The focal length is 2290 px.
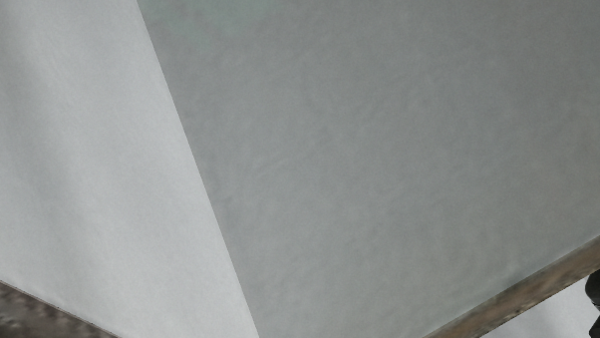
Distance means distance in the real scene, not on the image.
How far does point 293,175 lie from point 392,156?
0.079ft

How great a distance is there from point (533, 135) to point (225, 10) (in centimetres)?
8.8

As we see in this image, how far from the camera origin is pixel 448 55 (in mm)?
492

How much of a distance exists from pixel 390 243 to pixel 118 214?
0.061m

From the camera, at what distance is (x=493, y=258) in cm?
47.0

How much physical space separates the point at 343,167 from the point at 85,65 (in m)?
0.060

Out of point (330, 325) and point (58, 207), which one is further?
point (330, 325)

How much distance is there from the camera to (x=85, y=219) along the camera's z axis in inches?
17.49

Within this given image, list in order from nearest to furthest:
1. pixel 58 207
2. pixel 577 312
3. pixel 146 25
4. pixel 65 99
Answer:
pixel 58 207 < pixel 65 99 < pixel 146 25 < pixel 577 312

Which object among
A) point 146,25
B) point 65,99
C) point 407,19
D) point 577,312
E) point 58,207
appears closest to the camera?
point 58,207

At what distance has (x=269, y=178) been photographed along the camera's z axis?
50.4 centimetres

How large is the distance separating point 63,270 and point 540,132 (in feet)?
0.360

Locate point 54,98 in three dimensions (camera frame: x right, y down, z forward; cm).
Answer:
(-5.0, -1.4, 46.3)

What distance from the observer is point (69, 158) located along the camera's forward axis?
0.454 meters

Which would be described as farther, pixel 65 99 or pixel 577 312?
pixel 577 312

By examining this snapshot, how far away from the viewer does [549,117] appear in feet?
1.556

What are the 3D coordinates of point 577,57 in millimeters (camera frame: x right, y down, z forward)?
(58, -23, 476)

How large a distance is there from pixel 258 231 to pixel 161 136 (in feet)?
0.100

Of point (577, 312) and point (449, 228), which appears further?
point (577, 312)

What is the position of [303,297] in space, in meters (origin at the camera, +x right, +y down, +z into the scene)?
(0.001, 0.027, 0.489)

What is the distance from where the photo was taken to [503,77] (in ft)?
1.584

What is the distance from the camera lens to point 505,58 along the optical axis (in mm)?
484

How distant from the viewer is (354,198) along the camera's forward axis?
1.612 ft
